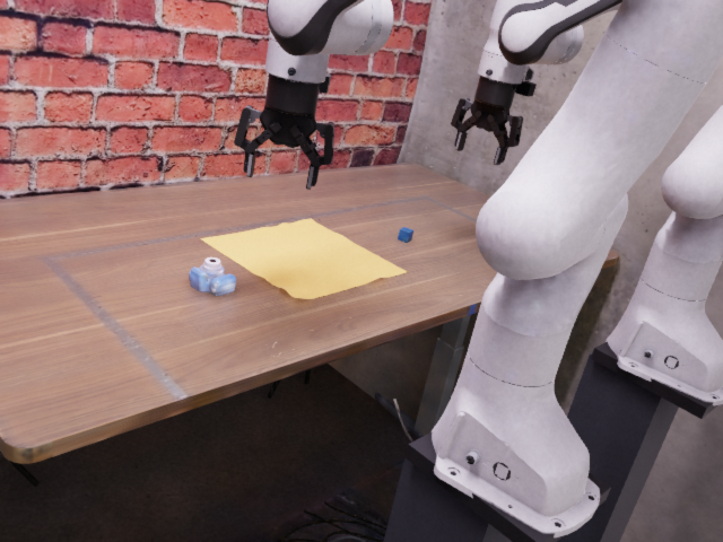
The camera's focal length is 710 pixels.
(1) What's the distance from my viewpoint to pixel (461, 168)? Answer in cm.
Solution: 214
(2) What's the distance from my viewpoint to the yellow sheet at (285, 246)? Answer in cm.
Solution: 146
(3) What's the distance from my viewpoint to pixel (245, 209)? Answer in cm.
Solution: 162
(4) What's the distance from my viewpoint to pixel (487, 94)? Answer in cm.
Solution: 138
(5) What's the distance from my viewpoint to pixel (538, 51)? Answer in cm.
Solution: 121
